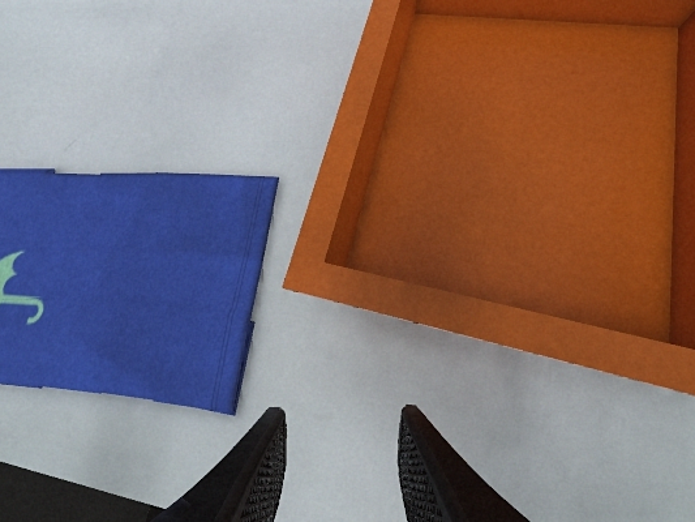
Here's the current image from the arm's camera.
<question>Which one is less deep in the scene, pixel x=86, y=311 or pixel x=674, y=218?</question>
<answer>Pixel x=674, y=218.</answer>
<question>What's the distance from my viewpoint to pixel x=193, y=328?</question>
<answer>~10.3 inches.</answer>
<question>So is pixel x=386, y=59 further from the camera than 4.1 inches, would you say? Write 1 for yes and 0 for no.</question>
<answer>1</answer>
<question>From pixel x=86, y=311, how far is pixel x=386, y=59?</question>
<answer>~13.8 inches.</answer>
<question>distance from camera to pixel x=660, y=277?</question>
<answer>~9.0 inches.</answer>
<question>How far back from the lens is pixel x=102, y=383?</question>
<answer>~10.2 inches.</answer>
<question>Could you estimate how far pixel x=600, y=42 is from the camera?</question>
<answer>~11.3 inches.</answer>
